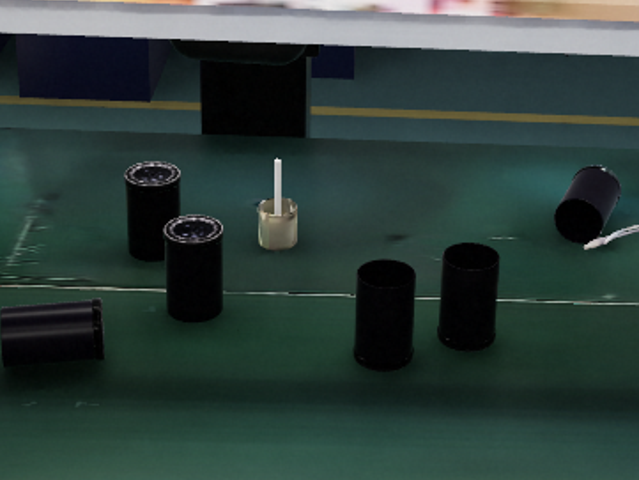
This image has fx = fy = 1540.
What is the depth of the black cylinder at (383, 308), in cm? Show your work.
Actual span ≈ 11.6 cm
Endpoints: (382, 371), (385, 258)
Apparent span = sqrt((385 - 382)^2 + (371 - 258)^2) = 113 px
Distance from the camera = focal length * actual span / apparent span = 1540 * 11.6 / 113 = 158.1 cm
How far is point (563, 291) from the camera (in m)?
1.758
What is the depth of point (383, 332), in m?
1.567
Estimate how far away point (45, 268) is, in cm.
174.4
